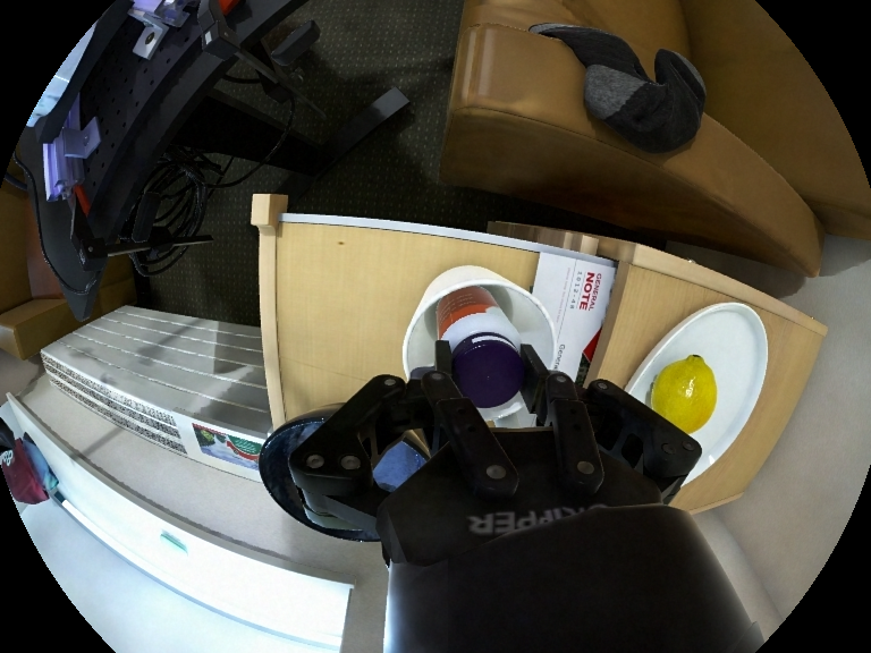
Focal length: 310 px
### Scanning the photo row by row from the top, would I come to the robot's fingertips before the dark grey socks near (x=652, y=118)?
Nope.

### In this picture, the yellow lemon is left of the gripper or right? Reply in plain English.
Aligning the TCP with the yellow lemon requires a shift to the right.

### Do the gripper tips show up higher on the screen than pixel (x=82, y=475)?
Yep.

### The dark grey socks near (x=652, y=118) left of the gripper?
Nope.

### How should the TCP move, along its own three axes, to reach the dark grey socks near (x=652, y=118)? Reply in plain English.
Using the gripper's own axes, the move from the fingertips to the dark grey socks near (x=652, y=118) is 145 mm to the right, 170 mm up and 61 mm forward.

